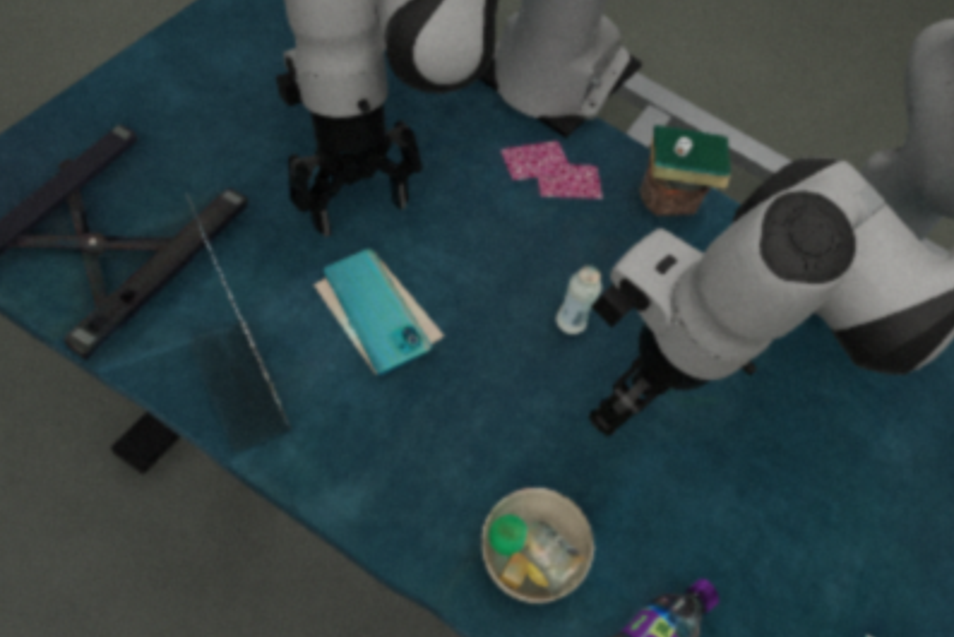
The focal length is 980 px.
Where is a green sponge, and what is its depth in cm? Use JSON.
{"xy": [707, 169], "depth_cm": 126.7}
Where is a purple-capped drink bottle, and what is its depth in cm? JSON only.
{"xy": [659, 633], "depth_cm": 96.5}
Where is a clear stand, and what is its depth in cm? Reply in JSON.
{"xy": [243, 380], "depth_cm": 107.9}
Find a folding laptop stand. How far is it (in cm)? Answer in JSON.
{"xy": [159, 265], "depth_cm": 112.3}
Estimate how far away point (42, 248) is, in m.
1.121
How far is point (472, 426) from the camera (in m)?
1.109
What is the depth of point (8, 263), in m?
1.102
